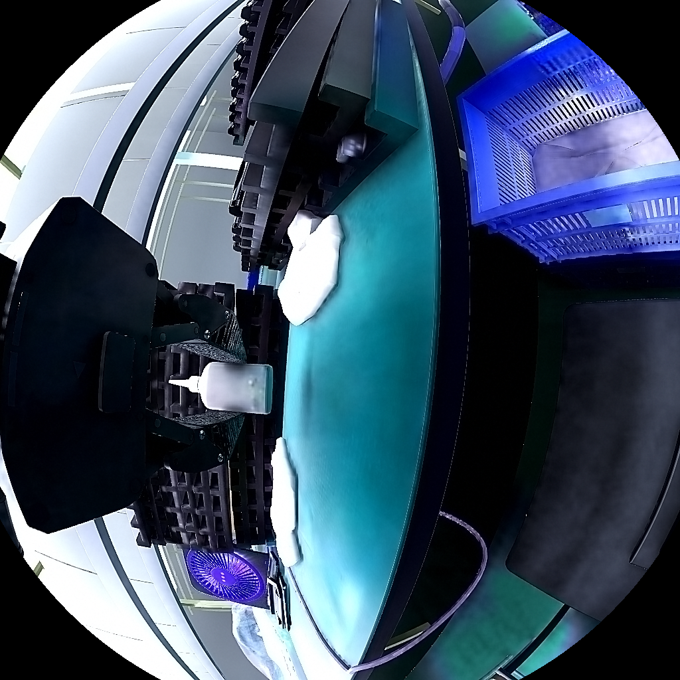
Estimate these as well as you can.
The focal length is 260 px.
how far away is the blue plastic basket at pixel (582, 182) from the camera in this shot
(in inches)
Around 6.5 inches.
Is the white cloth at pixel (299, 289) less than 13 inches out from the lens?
yep
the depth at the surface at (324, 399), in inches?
Approximately 6.2 inches.
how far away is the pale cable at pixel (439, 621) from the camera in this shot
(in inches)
Looks like 3.7 inches.
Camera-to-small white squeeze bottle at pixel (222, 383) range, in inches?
Close to 6.9 inches.
